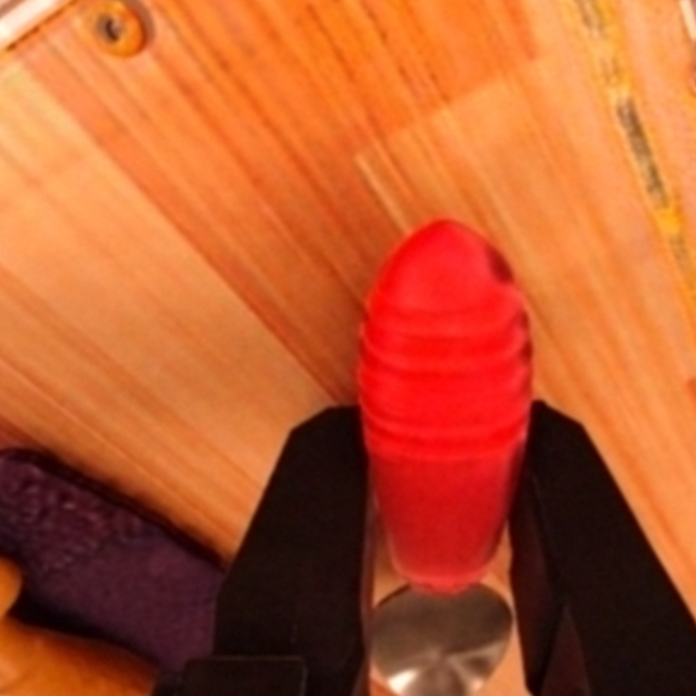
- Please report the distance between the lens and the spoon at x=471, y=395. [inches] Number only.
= 3.0
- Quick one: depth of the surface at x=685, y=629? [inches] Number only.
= 2.6
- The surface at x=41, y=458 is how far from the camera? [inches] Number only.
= 5.4
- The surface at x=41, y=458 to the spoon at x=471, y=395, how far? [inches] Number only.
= 3.8
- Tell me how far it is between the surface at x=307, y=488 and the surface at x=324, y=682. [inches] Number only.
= 0.9
